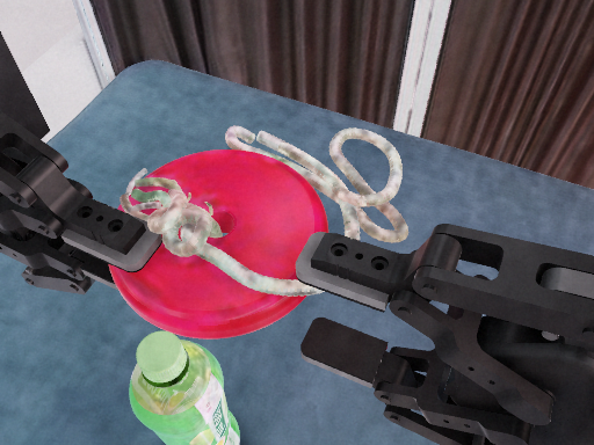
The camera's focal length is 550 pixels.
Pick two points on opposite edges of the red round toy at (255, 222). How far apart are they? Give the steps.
Real size ≈ 15.1 cm
Edges: (118, 288), (399, 155)
Size in the image = √((399 − 118)² + (288 − 155)²) = 311 px
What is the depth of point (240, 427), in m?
0.533
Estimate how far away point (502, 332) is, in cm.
19.9
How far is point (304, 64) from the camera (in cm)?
87.0
